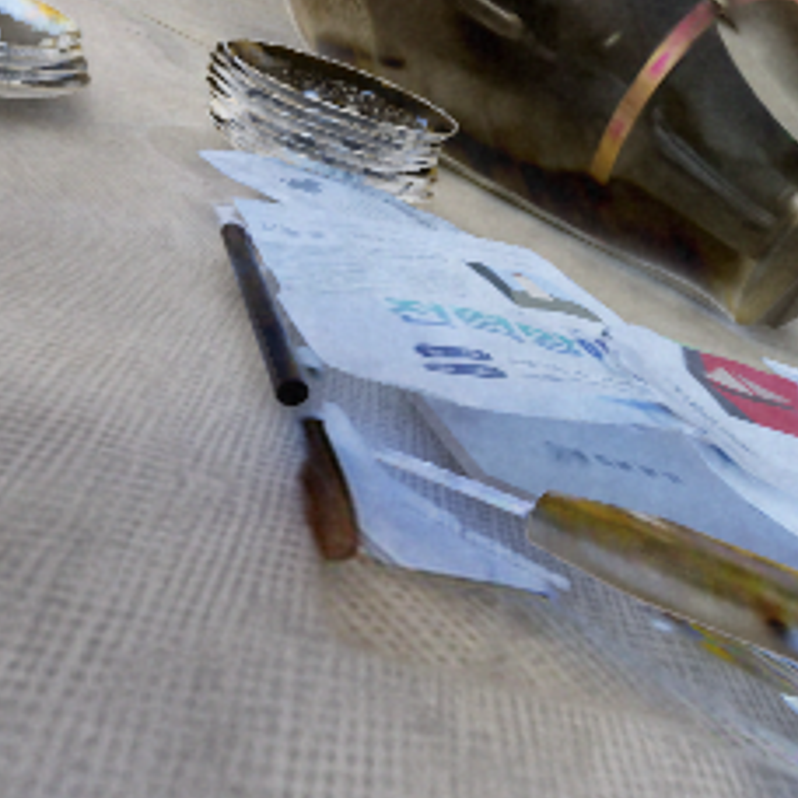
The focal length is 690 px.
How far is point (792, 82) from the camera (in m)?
0.72
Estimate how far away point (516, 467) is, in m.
0.31
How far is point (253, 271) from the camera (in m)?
0.40
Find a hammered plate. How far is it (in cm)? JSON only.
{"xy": [365, 110], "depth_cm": 66.4}
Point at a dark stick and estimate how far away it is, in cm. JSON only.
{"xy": [292, 376], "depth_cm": 31.7}
